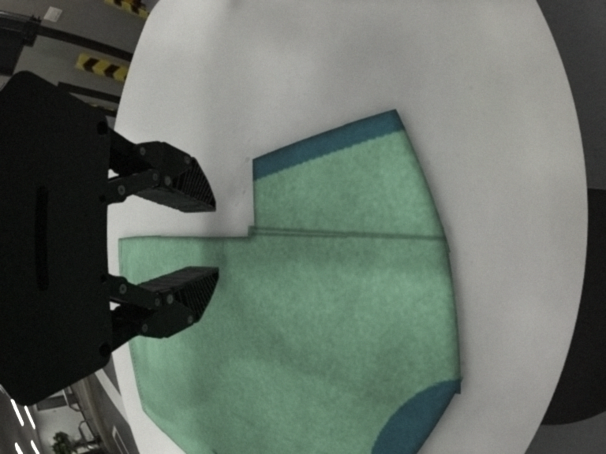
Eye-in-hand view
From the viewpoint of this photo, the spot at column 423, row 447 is 11.3 centimeters away.
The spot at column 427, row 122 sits 12.3 centimeters from the camera.
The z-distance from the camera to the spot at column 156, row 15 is 36.8 centimeters.
